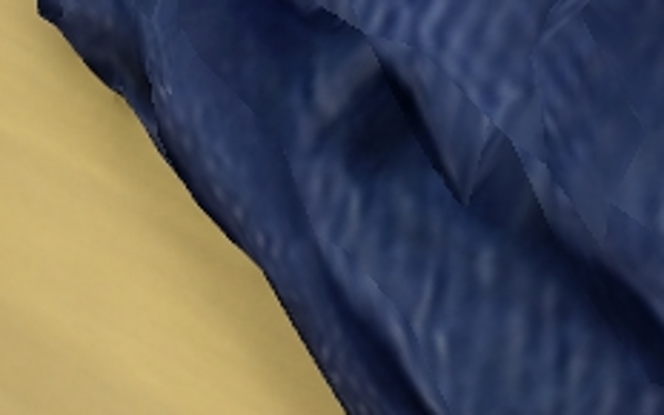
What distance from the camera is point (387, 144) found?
18.6cm

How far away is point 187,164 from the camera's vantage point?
0.205 metres

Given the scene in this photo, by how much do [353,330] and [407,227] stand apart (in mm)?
14

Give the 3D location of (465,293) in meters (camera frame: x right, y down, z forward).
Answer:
(0.015, 0.010, 0.169)

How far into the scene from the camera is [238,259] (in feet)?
0.759

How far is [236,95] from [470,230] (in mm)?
41

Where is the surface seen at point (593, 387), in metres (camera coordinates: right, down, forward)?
(0.026, 0.018, 0.154)

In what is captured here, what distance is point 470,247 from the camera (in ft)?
0.559

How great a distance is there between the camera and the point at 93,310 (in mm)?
227

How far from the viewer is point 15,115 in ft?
0.827

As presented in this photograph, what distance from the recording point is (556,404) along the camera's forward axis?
15.4cm

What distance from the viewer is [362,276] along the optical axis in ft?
0.583

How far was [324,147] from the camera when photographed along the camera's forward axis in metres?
0.188

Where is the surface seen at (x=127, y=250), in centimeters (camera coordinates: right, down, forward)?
(-3.2, 0.7, 23.4)

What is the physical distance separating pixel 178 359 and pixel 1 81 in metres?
0.067
